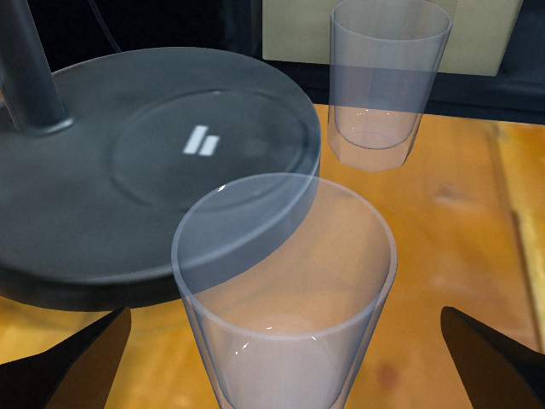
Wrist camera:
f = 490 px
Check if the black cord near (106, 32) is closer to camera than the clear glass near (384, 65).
no
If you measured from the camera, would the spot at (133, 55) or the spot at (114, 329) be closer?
the spot at (114, 329)
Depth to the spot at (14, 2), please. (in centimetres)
approx. 19.0 cm
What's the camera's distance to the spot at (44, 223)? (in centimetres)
approx. 18.6 cm
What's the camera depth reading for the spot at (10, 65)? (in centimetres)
approx. 20.2 cm
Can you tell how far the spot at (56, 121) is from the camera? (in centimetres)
approx. 22.6 cm
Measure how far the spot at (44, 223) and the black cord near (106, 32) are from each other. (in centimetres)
approx. 12.3 cm
